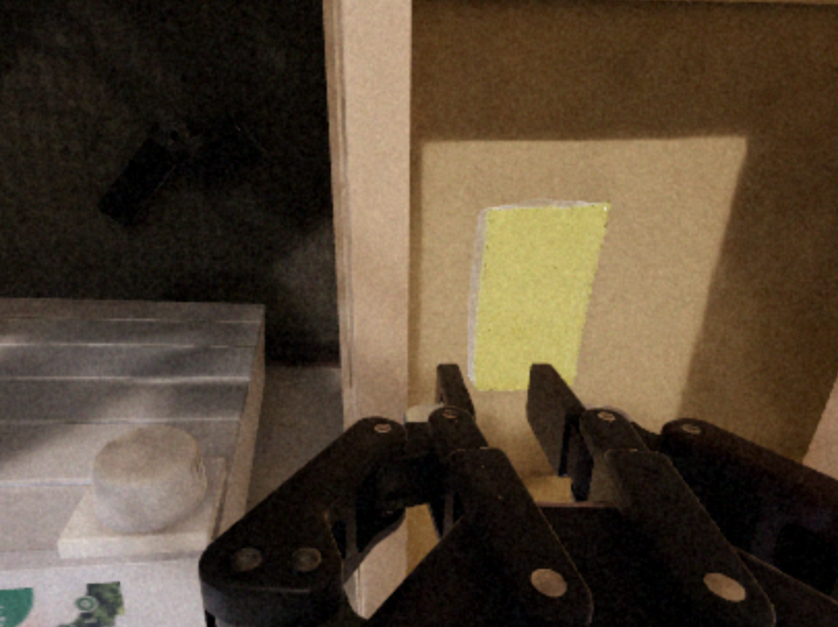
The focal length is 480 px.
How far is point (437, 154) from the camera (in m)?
0.27
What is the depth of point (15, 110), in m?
0.70
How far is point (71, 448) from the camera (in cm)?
35.7
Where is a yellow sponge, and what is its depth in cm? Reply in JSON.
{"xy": [549, 305], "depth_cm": 29.0}
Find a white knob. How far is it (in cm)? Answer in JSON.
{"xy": [156, 470], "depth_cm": 27.4}
